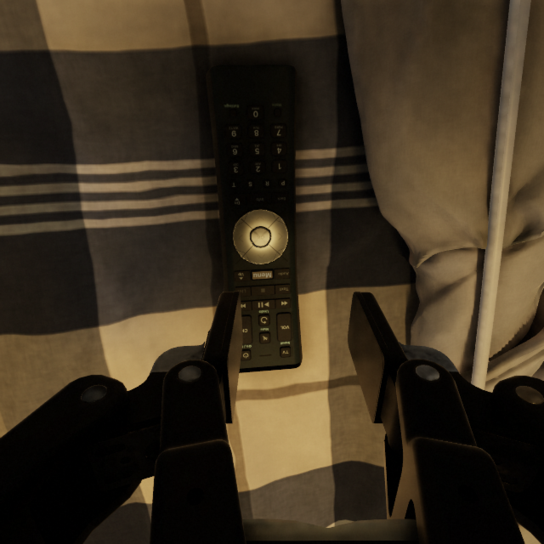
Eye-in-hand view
**Question:** What's the distance to the white clothes hanger @ <495, 240> from the camera position? Round it. Write numbers in words.
**Answer:** eighteen centimetres

**Question:** What's the camera-distance offset of the spot at pixel <488, 248> beyond the spot at pixel <110, 503>? Round it. Write numbers in words.
**Answer:** eleven centimetres

**Question:** how far is the white clothes hanger @ <495, 240> from the remote @ <246, 202> in real life
Round it. Write numbers in words.
**Answer:** thirteen centimetres

**Question:** Give me the depth of the spot at pixel <246, 189>. Round it. Write numbers in words.
**Answer:** twenty centimetres

**Question:** For this image, determine the depth of the remote @ <246, 202>. Round it. Write numbers in words.
**Answer:** twenty-one centimetres

**Question:** The spot at pixel <531, 95> further away than the spot at pixel <199, 312>?
**Answer:** no

